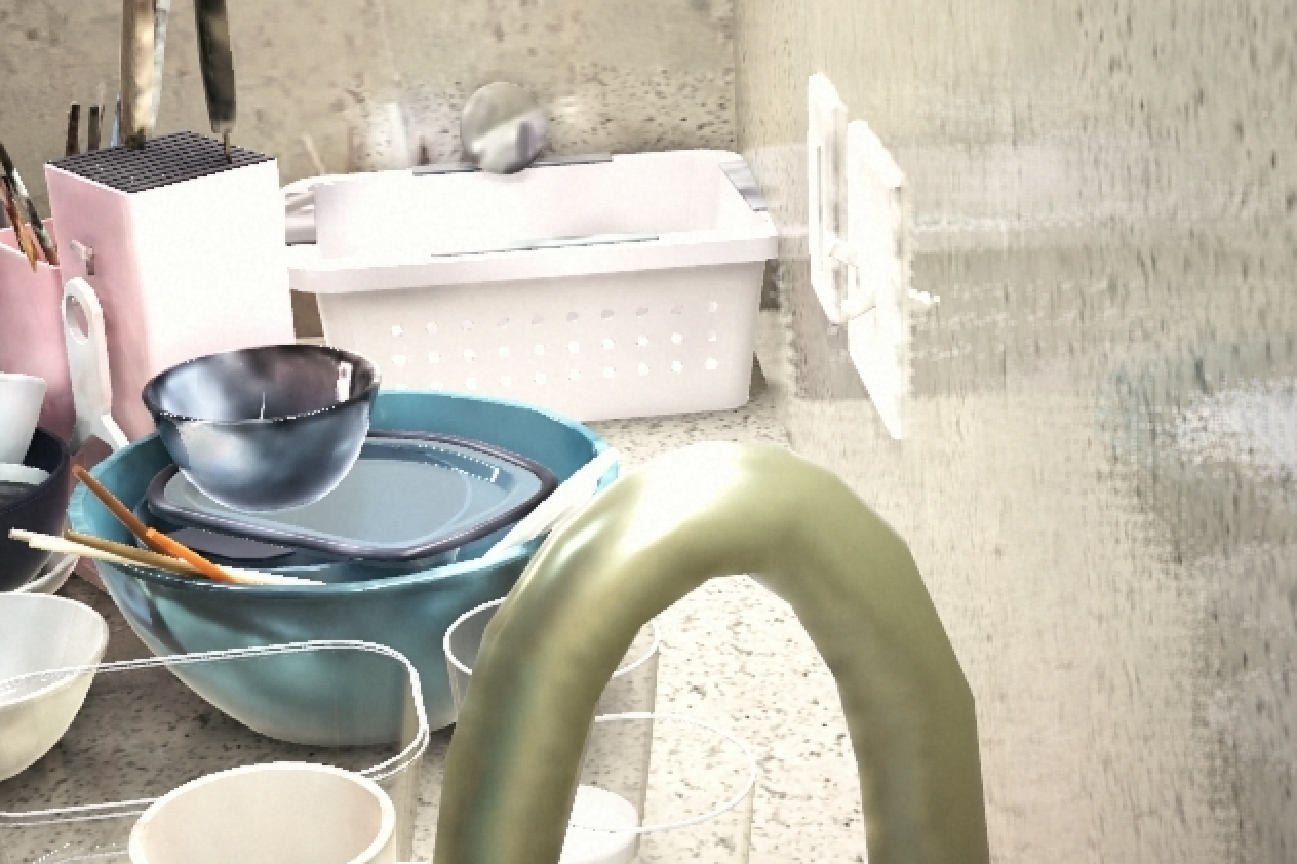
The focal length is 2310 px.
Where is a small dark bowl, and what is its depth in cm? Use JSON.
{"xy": [282, 401], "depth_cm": 118.4}
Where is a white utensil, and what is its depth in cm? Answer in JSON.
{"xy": [528, 528], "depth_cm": 101.3}
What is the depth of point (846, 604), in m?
0.431
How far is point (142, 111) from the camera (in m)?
1.224
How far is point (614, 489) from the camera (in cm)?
42.4
